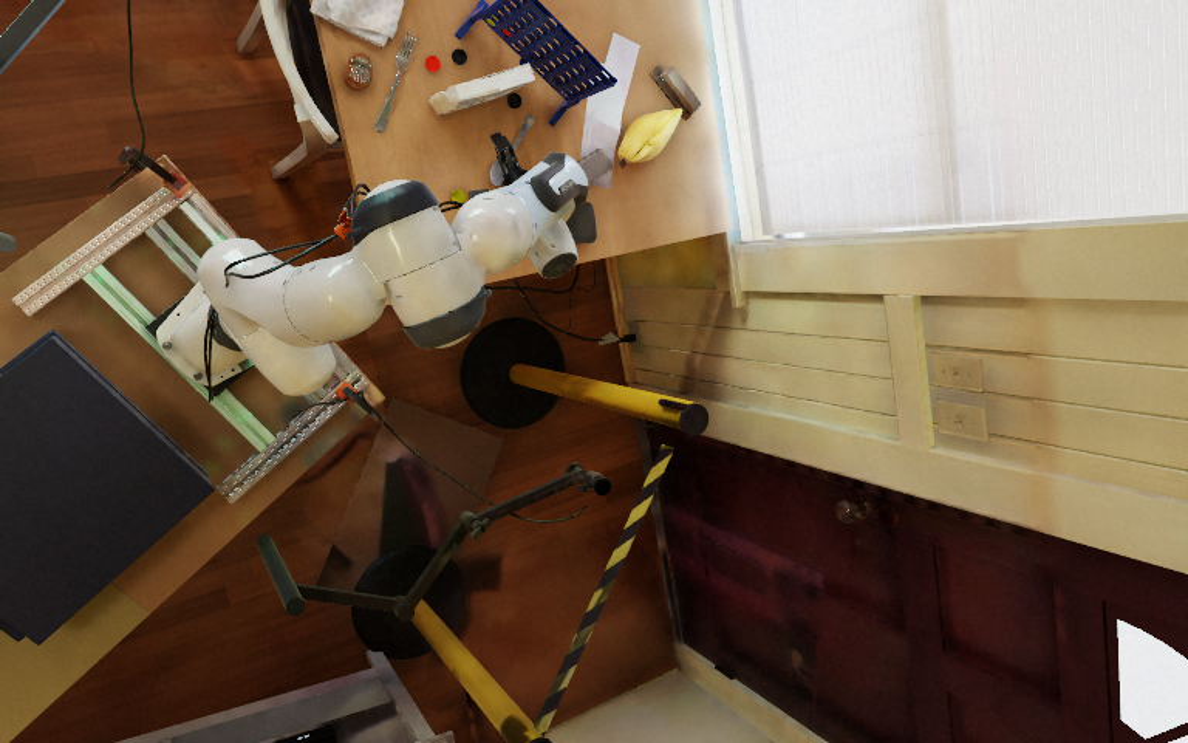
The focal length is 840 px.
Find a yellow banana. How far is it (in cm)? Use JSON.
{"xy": [639, 143], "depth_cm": 188.2}
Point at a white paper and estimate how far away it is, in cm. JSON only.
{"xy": [621, 51], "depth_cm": 190.3}
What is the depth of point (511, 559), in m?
2.716
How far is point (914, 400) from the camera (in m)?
1.738
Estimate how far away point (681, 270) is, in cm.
243.3
